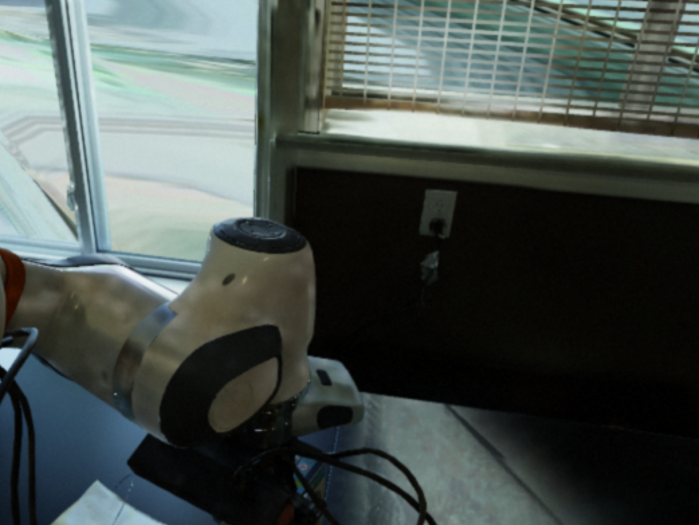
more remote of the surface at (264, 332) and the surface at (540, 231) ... the surface at (540, 231)
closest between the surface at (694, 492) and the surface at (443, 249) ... the surface at (694, 492)
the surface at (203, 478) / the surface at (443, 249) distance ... 127 centimetres
